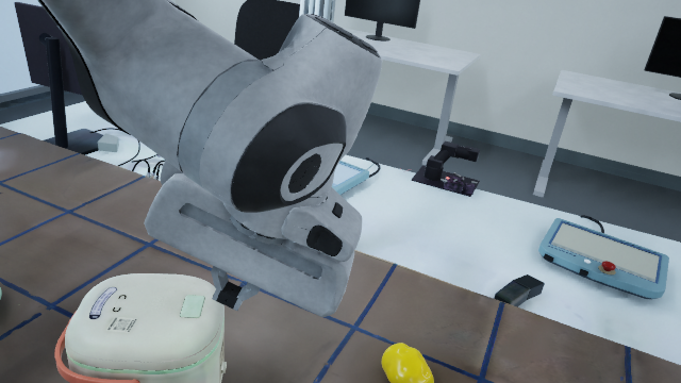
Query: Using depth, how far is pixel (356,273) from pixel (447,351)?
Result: I'd say 26.2 cm.
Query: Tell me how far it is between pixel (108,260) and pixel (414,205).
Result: I'd say 88.9 cm.
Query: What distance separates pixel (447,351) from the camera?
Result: Pixel (447,351) sits about 92.5 cm away.
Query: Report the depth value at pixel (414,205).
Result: The camera is 159.2 cm from pixel (414,205).
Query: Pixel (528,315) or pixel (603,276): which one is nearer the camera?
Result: pixel (528,315)
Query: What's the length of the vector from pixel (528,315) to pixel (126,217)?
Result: ~91.2 cm
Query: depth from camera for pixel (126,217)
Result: 120.4 cm from the camera.
